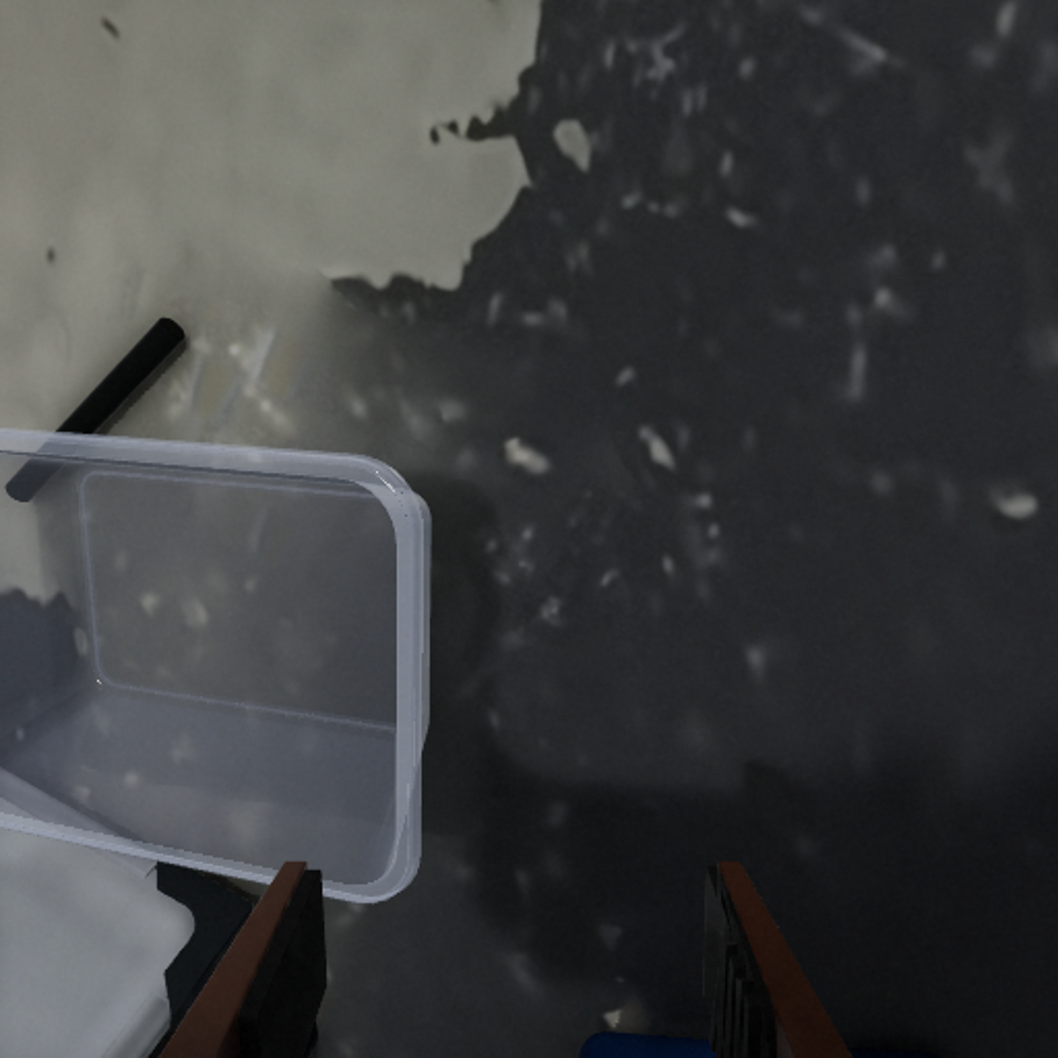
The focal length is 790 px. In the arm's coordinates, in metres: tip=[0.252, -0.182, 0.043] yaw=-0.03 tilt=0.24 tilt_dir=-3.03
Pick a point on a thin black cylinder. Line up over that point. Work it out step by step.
Thin black cylinder: pixel (153, 352)
Spot straight below the gripper: (592, 714)
Offset right in the picture: about -0.136 m
Offset up in the picture: about 0.107 m
Picture right, in the arm's axes = (cos(yaw), sin(yaw)) = (cos(-0.03), sin(-0.03)) = (1.000, -0.030)
Picture up, in the arm's axes = (-sin(yaw), cos(yaw)) = (0.030, 1.000)
Move = offset right * picture right + offset up * picture up = -0.136 * (1.000, -0.030) + 0.107 * (0.030, 1.000) = (-0.133, 0.111) m
Target = tip + move = (0.252, -0.182) + (-0.133, 0.111) = (0.119, -0.071) m
Length of the move = sqrt((-0.133)^2 + 0.111^2) = 0.173 m
Lined up before the move (within 0.02 m)? 0.173 >= 0.02, so no
